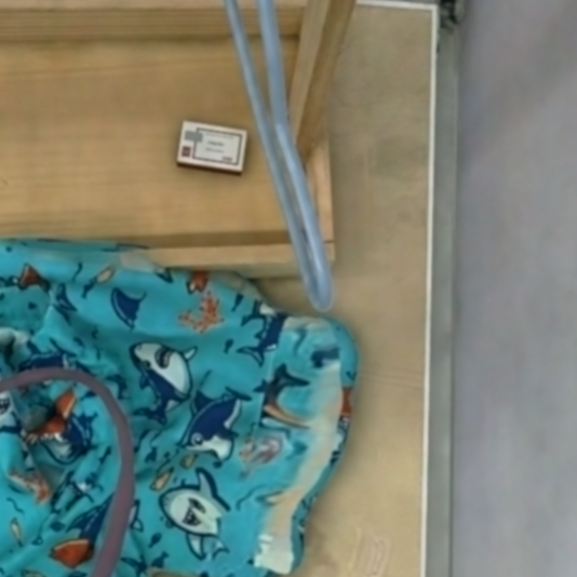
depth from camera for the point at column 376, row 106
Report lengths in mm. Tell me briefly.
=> Maybe 690mm.
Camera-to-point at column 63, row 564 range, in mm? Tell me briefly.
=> Maybe 538mm.
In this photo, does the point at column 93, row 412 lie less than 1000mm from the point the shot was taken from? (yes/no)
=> Yes.
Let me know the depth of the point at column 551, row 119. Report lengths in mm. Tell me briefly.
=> Estimated at 522mm.
